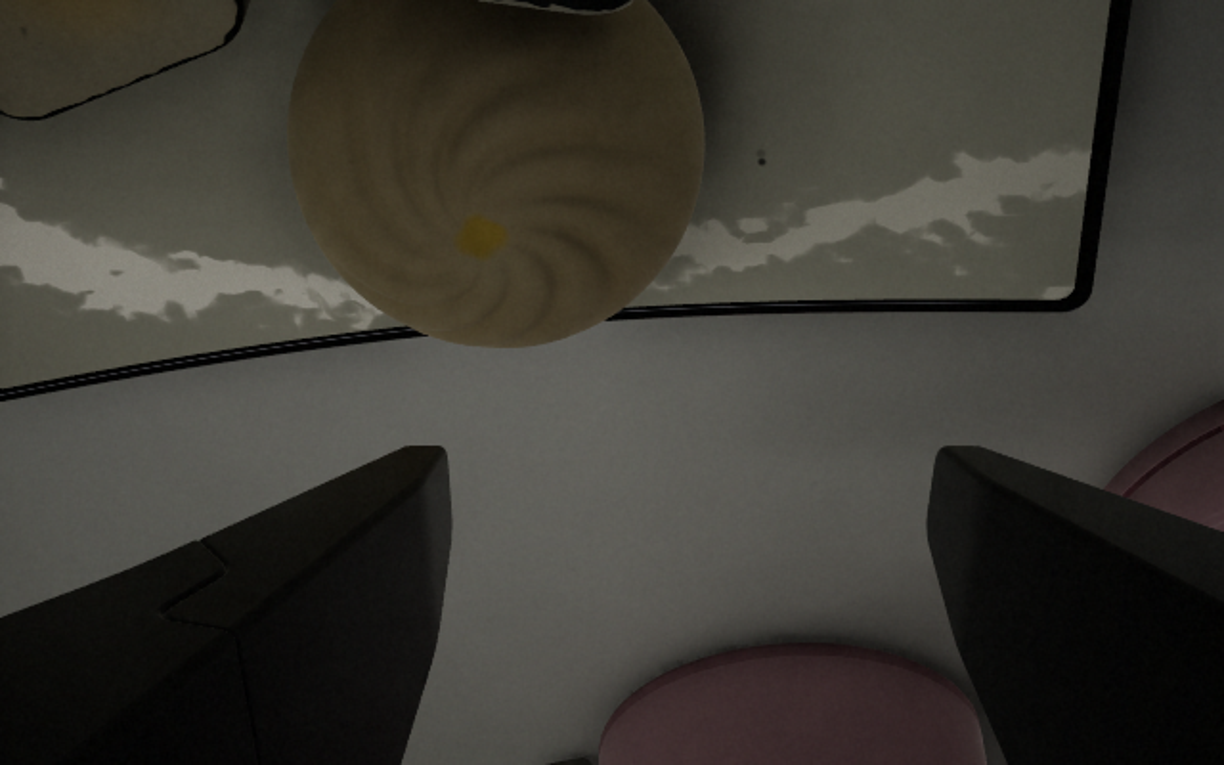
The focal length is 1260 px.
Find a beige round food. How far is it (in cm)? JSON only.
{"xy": [568, 155], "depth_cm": 16.4}
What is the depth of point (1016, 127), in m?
0.192
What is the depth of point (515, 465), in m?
0.277
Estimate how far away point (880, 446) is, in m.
0.272
